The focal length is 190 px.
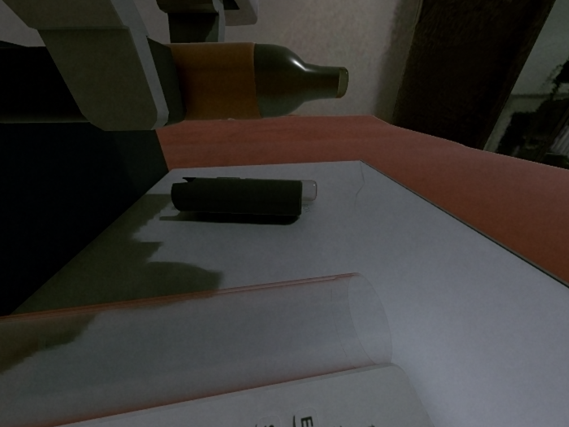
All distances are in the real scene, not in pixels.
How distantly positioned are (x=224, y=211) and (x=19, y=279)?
0.096m

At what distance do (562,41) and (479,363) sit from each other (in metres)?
1.334

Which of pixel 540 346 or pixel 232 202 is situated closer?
pixel 540 346

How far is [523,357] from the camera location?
60mm

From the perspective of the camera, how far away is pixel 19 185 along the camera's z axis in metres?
0.094

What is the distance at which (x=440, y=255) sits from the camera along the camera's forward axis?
101 millimetres

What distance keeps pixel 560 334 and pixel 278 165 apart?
23.7 cm

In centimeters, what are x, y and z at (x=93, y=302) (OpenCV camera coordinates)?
(-8.3, 3.9, 8.5)

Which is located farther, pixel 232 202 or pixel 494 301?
pixel 232 202

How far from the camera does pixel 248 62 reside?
51 millimetres

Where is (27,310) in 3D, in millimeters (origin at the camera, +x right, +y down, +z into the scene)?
(-107, 41, 84)

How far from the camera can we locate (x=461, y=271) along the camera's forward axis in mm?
92

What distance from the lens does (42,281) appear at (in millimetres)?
101

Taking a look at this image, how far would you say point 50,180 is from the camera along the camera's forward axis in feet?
0.355

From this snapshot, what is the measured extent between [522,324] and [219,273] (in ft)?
0.429

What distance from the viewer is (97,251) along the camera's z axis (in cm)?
11.4

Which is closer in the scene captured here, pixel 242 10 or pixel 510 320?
pixel 510 320

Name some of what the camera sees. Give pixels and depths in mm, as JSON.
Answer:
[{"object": "black cylindrical tube", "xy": [246, 202], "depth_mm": 128}]
